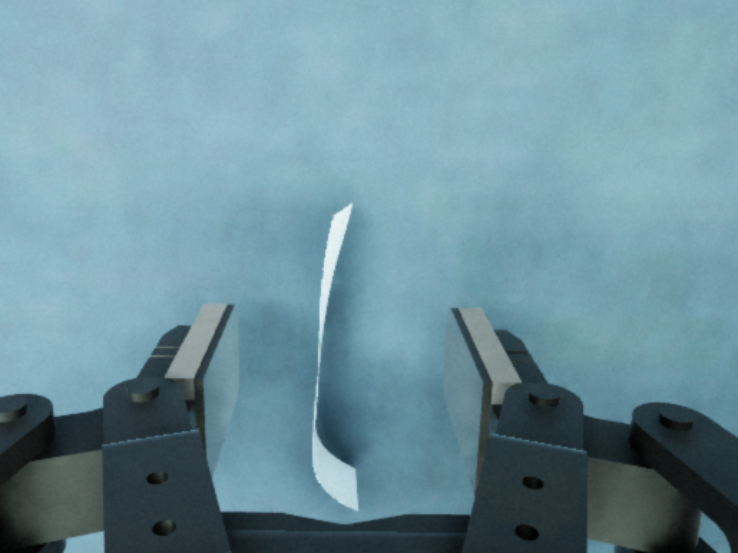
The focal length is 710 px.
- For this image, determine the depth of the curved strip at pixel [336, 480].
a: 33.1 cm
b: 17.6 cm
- b
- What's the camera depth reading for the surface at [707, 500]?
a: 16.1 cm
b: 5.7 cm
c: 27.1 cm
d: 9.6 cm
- d
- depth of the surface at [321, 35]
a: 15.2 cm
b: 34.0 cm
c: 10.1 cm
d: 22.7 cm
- a
